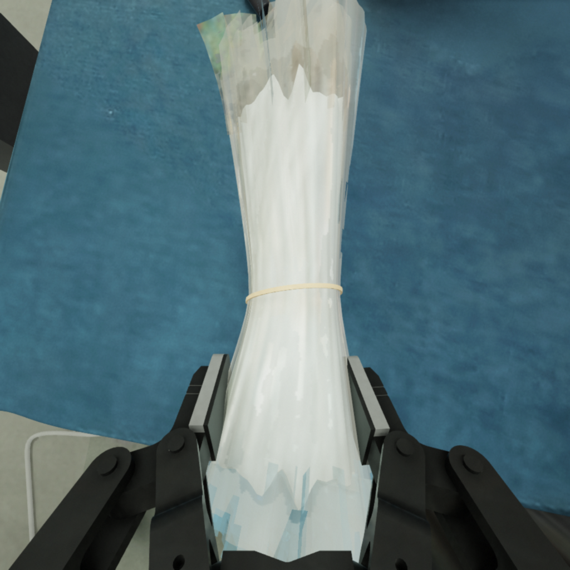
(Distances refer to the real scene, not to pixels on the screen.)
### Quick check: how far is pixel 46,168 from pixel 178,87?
14.2 cm

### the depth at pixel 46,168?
24.2 cm

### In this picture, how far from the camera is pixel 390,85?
25.0 cm

